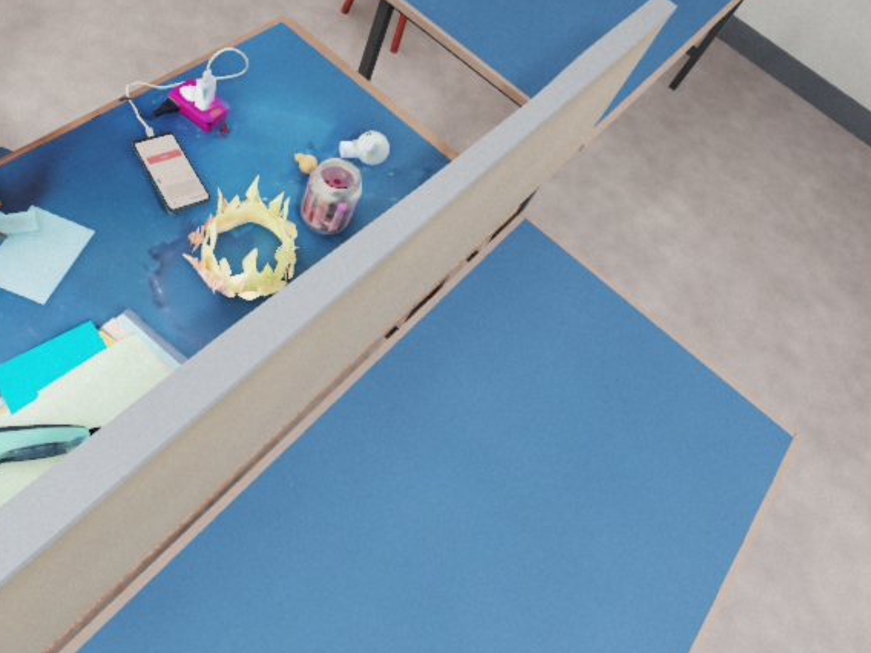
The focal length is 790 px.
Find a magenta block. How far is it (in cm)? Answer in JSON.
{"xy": [221, 111], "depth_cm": 140.5}
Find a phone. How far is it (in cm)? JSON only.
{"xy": [160, 167], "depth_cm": 133.4}
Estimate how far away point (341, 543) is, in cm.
107.6
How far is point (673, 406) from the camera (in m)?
1.35
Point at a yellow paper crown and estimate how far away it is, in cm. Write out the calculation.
Position in the image: (227, 215)
Endpoints: (218, 291), (279, 194)
Size in pixels = sqrt((279 - 218)^2 + (291 - 194)^2) = 115 px
Actual size ≈ 18.6 cm
Distance from the camera = focal length * actual size / size in pixels = 790 * 18.6 / 115 = 127.8 cm
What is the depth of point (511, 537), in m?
1.15
